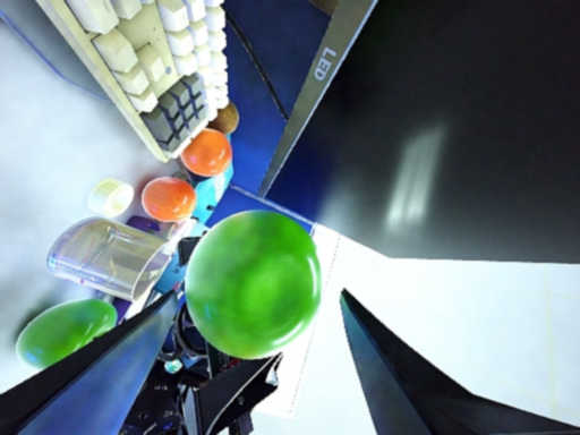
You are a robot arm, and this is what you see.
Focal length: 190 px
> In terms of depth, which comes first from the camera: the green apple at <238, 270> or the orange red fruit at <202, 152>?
the green apple
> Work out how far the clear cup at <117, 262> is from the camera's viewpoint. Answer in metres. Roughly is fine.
approx. 0.20 metres
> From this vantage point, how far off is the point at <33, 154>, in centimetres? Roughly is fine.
approx. 15 centimetres
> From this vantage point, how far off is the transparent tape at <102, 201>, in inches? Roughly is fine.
approx. 8 inches
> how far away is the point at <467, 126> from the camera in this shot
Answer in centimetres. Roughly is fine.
approx. 13 centimetres
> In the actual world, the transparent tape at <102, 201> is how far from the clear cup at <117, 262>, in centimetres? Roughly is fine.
approx. 7 centimetres
